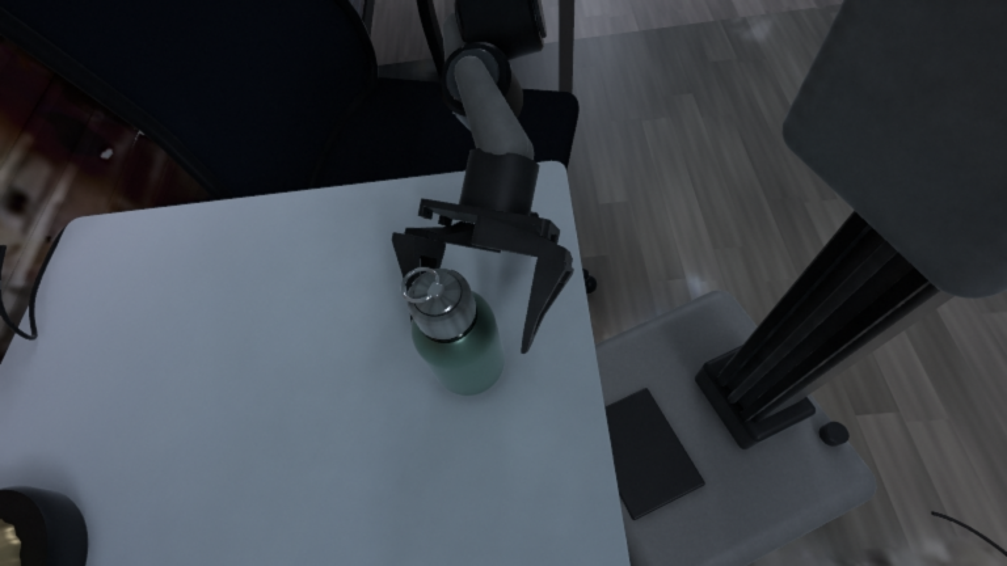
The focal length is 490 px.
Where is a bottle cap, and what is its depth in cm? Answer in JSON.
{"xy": [429, 301], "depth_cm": 32.4}
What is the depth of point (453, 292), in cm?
32.5
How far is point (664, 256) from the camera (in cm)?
135.7
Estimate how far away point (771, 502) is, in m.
0.86
